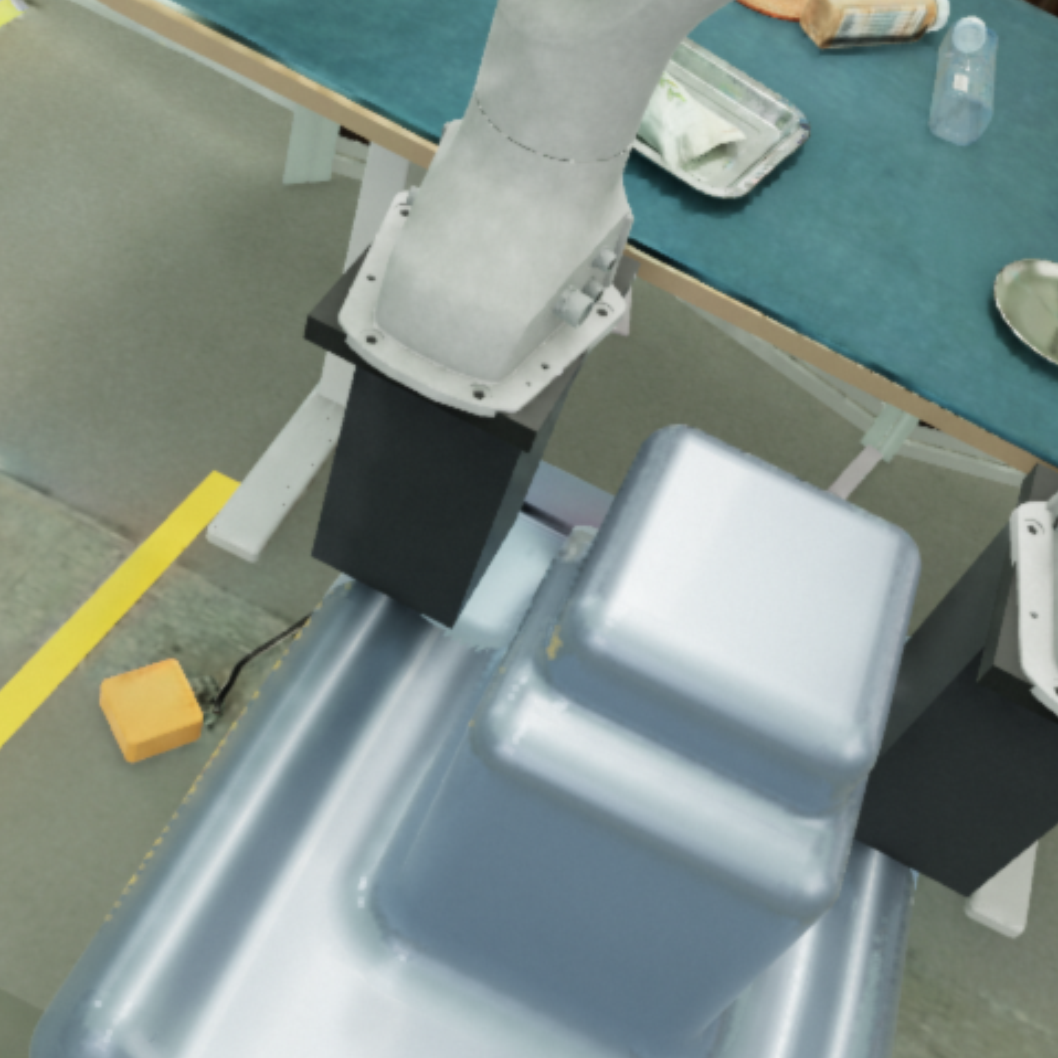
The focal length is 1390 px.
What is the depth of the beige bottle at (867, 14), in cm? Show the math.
True size ≈ 14.2 cm
Edges: (799, 18), (936, 11)
Size in the image = √((936 − 799)² + (18 − 11)²) = 137 px
Depth = focal length × true size / size in the image = 1390 × 14.2 / 137 = 144.1 cm
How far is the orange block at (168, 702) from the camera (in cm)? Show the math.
True size ≈ 11.8 cm
Edges: (110, 724), (218, 685)
Size in the image = √((218 − 110)² + (724 − 685)²) = 115 px
Depth = focal length × true size / size in the image = 1390 × 11.8 / 115 = 142.6 cm
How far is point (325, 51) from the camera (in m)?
1.138
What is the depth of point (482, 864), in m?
0.934
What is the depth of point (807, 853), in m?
0.845
